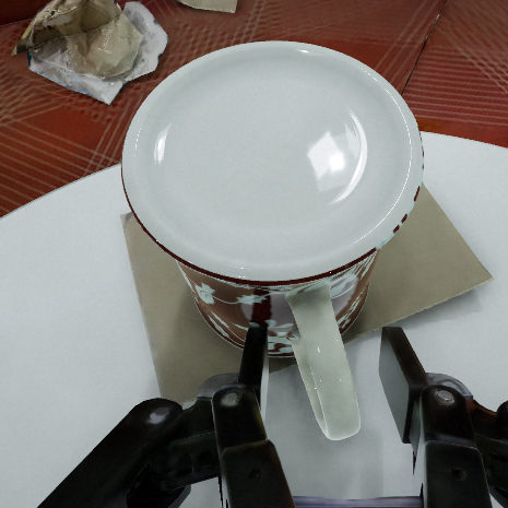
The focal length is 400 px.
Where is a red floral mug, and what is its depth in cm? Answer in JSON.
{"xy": [296, 234], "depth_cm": 11.1}
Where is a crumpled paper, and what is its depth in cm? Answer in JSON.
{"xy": [78, 33], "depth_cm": 68.1}
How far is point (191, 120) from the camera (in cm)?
12.8
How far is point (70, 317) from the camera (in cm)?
19.8
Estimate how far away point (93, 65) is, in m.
0.639
